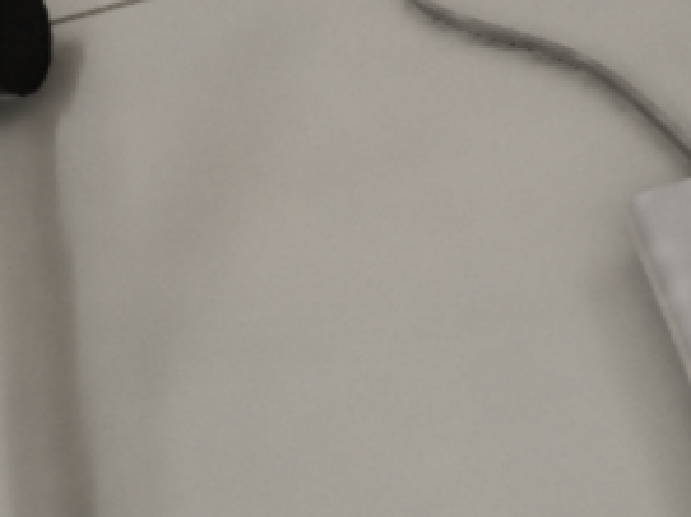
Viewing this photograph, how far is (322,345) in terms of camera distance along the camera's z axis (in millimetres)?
425

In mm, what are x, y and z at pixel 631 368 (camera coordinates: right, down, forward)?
(87, 34, 387)

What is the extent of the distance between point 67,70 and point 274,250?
16.4cm

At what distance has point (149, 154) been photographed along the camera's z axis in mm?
512

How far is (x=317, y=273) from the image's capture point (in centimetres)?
44.6

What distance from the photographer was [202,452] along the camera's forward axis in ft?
1.347

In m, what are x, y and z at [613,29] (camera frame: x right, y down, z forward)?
(0.101, -0.087, 0.483)

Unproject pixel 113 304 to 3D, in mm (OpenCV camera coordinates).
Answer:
(-85, 17, 464)

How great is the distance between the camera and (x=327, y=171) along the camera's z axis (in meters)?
0.477

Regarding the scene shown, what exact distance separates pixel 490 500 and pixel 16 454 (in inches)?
6.59

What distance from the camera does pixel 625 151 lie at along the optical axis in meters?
0.442

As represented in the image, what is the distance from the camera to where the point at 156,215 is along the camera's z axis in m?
0.488

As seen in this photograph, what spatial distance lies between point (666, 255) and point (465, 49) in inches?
6.07

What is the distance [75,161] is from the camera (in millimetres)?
521

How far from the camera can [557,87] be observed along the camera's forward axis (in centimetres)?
47.1
